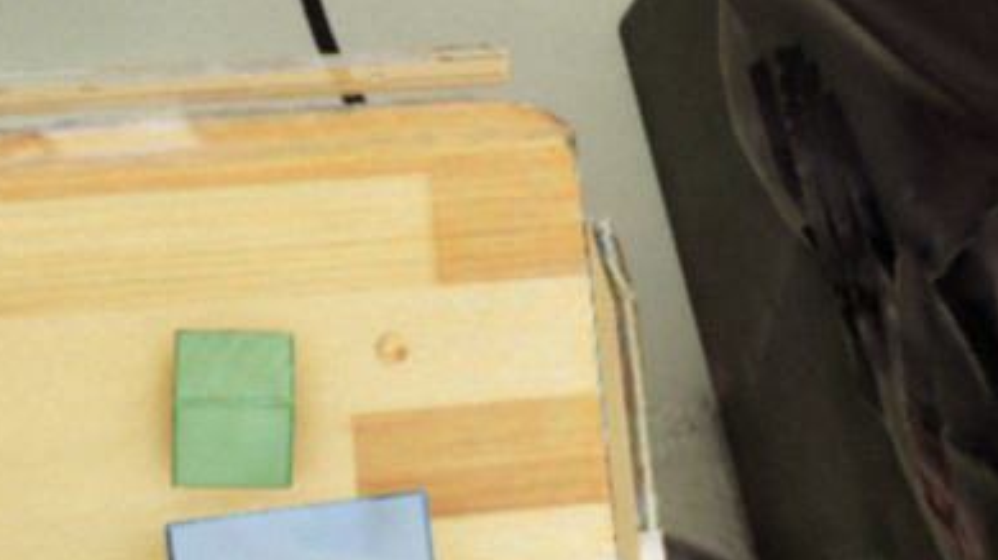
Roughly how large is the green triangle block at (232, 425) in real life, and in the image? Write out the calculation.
Physical size: about 4.0 cm
Edges: (232, 329), (232, 487)
Size in pixels = 487 - 329 = 158 px
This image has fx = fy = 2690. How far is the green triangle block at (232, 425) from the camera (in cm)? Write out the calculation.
Depth = focal length * physical size / size in pixels = 2690 * 4.0 / 158 = 68.1 cm
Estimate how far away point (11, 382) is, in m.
0.674
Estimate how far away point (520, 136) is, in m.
0.705
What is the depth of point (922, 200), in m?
0.764
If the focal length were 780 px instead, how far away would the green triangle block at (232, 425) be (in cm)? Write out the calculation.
Depth = focal length * physical size / size in pixels = 780 * 4.0 / 158 = 19.7 cm
